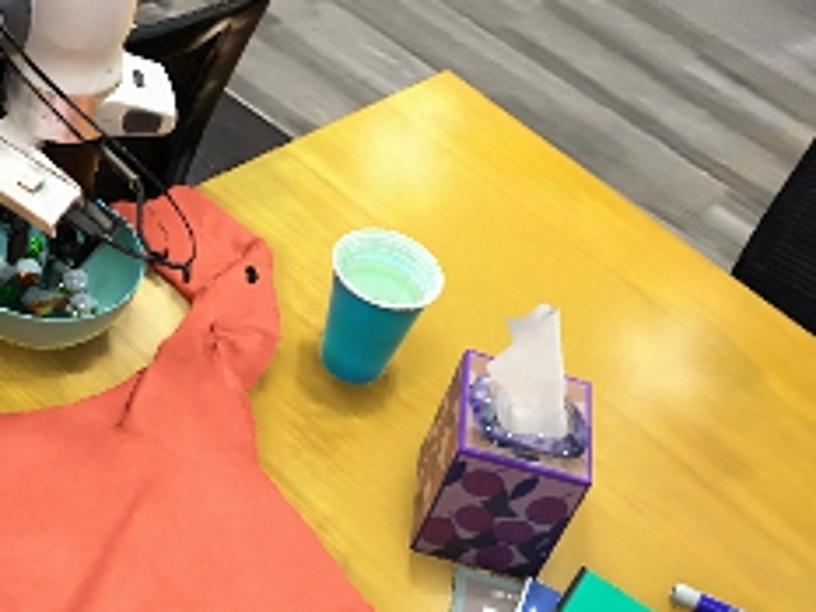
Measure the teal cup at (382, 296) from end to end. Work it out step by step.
Actual span ≈ 13.6 cm
Edge pixels: (370, 383), (392, 231)
Apparent span = √((392 - 370)² + (383 - 231)²) = 154 px
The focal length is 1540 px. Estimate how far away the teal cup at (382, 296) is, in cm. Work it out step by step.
Depth = focal length × actual span / apparent span = 1540 × 13.6 / 154 = 136.0 cm
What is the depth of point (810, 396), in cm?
150.0
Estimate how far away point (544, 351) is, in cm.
112.8
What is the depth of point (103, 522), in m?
1.179
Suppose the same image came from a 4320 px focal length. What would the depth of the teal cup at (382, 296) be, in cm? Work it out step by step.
Depth = focal length × actual span / apparent span = 4320 × 13.6 / 154 = 381.5 cm
